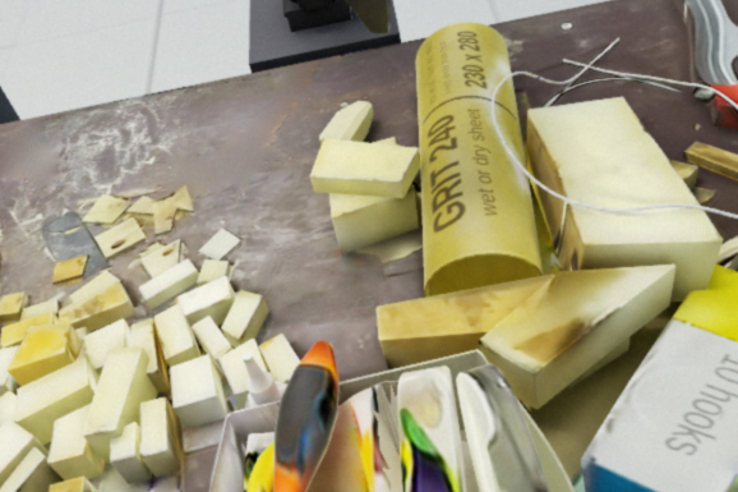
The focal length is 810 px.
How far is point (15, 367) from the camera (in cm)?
51.4
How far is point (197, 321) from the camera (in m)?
0.534
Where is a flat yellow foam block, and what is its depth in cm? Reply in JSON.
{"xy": [379, 161], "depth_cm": 54.0}
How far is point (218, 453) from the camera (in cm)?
41.9
